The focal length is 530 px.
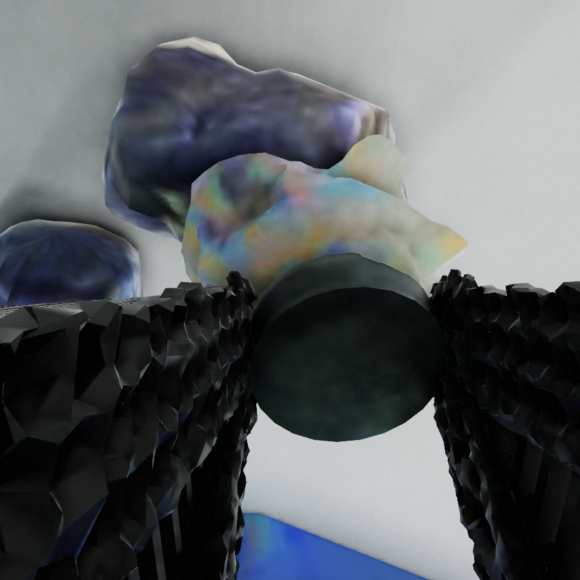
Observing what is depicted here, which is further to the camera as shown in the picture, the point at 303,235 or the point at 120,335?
the point at 303,235

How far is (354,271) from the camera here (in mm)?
68

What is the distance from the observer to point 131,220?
0.110 metres

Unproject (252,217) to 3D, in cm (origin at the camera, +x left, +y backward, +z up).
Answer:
(0.6, -8.1, 1.1)

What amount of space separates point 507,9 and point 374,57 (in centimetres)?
3.0

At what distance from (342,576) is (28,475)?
256 millimetres

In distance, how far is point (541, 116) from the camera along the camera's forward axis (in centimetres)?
12.9

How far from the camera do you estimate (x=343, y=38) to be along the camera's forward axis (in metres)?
0.121

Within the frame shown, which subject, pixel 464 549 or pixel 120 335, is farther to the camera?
pixel 464 549

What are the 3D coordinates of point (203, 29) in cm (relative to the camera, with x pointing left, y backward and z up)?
(2.0, -12.1, 6.0)

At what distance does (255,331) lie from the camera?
0.072 metres

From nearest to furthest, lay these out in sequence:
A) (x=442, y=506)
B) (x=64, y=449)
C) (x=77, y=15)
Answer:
1. (x=64, y=449)
2. (x=77, y=15)
3. (x=442, y=506)

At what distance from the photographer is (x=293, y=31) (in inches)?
4.73

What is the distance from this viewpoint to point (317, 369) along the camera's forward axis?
0.233 ft

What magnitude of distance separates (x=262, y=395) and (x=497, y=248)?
105 mm

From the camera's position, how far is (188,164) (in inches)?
3.80

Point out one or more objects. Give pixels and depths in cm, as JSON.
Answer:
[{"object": "figurine", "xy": [260, 160], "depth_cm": 8.2}]

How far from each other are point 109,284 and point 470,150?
101 mm
